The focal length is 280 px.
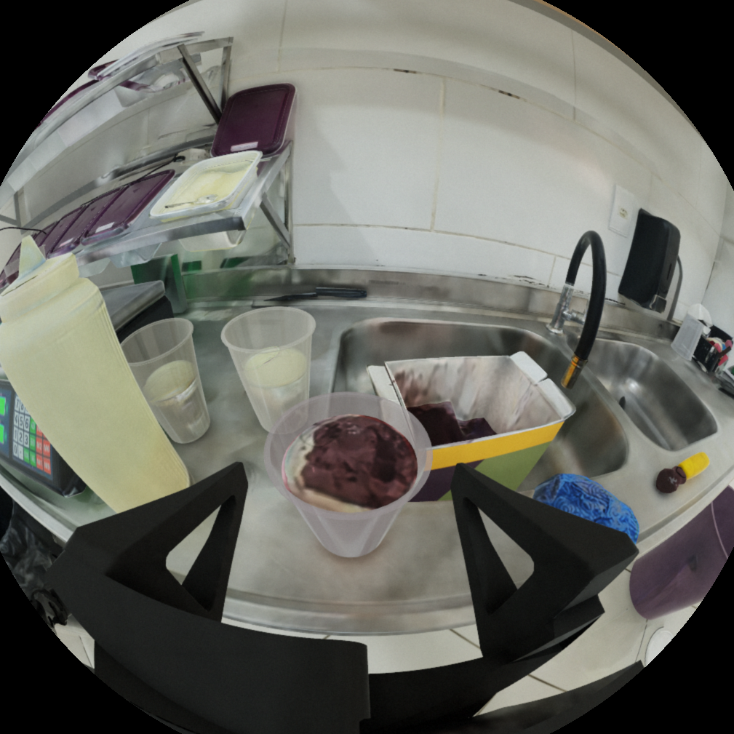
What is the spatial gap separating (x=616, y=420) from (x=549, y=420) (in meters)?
0.14

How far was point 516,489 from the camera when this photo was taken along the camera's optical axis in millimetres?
356

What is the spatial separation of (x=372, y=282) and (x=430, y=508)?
0.43 metres

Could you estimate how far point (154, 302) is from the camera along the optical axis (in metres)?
0.30

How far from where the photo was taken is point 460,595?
0.14 meters

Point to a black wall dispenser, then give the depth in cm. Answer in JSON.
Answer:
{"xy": [648, 278], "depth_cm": 42.0}

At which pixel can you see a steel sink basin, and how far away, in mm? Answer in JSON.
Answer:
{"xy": [638, 376], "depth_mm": 537}

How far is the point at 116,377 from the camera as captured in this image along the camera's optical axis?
0.364ft

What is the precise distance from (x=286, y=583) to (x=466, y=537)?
139 millimetres

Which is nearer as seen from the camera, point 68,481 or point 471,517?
point 471,517

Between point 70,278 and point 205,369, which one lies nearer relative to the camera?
point 70,278

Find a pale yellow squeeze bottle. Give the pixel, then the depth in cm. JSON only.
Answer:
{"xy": [70, 329], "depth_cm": 7.7}

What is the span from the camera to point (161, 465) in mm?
146

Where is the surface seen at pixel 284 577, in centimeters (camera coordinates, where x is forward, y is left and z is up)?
(15.2, 5.7, -14.6)

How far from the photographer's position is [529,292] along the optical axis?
53.2cm

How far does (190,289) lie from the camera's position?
1.703 feet

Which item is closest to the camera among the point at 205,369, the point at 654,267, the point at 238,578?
the point at 238,578

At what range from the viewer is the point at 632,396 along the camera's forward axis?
0.54m

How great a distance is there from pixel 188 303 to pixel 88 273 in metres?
0.24

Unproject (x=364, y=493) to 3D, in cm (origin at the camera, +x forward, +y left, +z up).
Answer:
(12.4, 0.1, -6.0)
